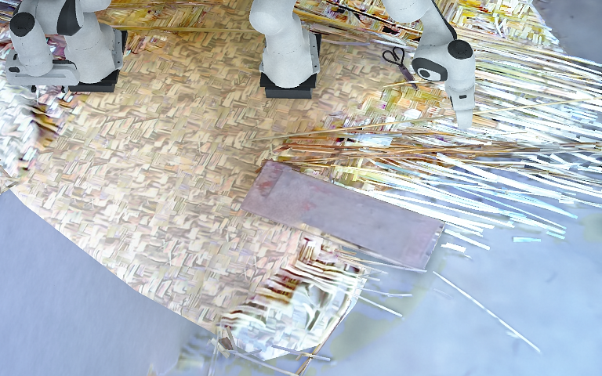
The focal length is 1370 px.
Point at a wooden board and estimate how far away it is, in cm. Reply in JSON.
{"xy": [404, 229], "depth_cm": 386.5}
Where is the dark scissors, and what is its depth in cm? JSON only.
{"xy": [401, 68], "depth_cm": 422.4}
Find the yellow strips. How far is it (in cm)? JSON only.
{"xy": [134, 2], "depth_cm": 446.8}
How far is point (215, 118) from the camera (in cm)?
418.0
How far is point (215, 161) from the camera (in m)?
4.09
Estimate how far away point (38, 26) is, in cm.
363.6
